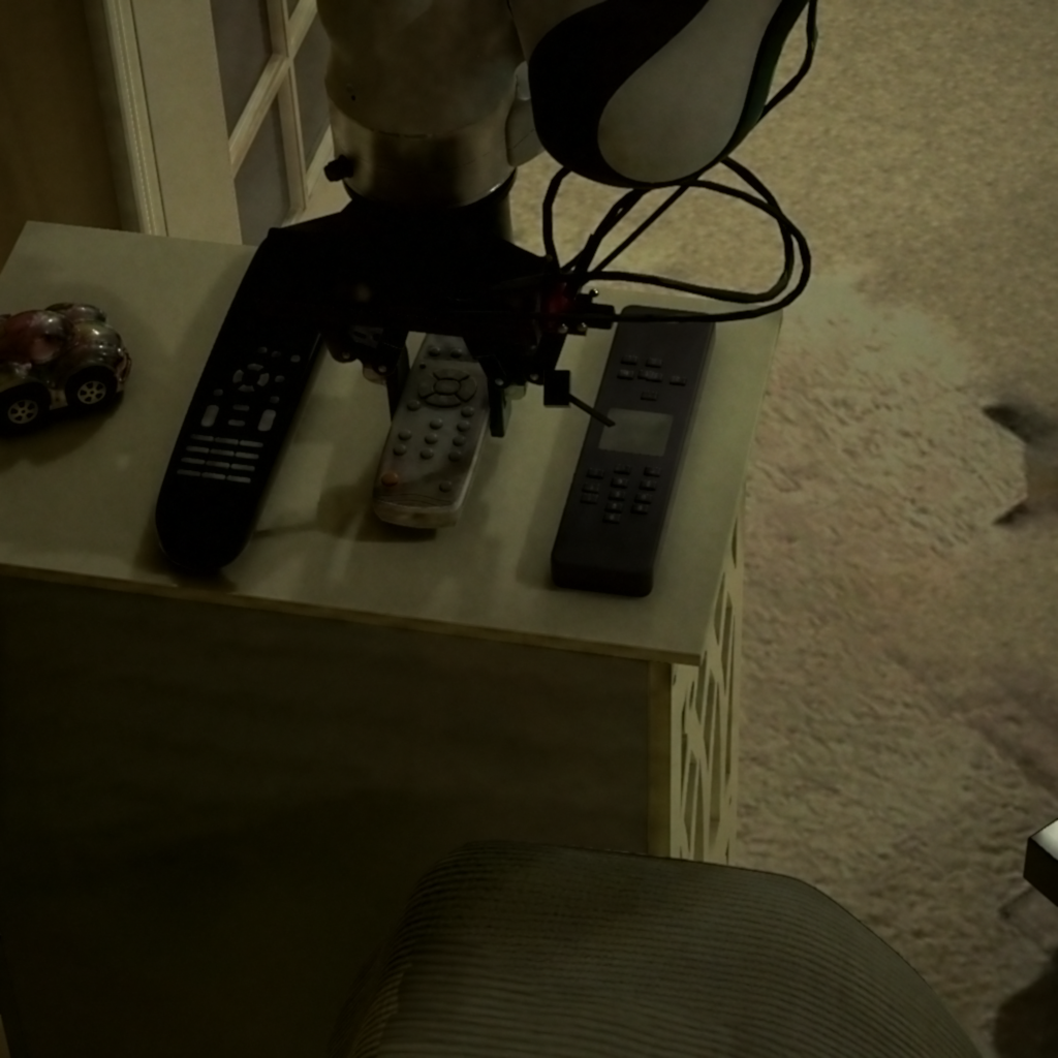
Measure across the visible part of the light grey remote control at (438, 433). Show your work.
Physical span ≈ 4.9 cm
Endpoints: (392, 419), (483, 448)
Span in pixels = √((483 - 392)² + (448 - 419)²) = 96 px
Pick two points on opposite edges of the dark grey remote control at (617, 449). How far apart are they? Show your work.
Physical span ≈ 5.3 cm
Endpoints: (582, 441), (683, 466)
Span in pixels = √((683 - 582)² + (466 - 441)²) = 104 px
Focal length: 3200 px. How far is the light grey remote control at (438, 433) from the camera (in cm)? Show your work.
Distance = focal length · physical span / span in pixels = 3200 · 4.9 / 96 = 163.3 cm
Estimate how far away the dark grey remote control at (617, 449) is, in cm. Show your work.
Distance = focal length · physical span / span in pixels = 3200 · 5.3 / 104 = 163.1 cm
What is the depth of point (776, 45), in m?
1.344
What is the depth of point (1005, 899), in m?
2.352
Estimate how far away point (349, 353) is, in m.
1.593
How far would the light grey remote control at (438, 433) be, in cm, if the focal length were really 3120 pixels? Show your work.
Distance = focal length · physical span / span in pixels = 3120 · 4.9 / 96 = 159.3 cm
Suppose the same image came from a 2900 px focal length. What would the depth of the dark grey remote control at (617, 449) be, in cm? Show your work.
Distance = focal length · physical span / span in pixels = 2900 · 5.3 / 104 = 147.8 cm
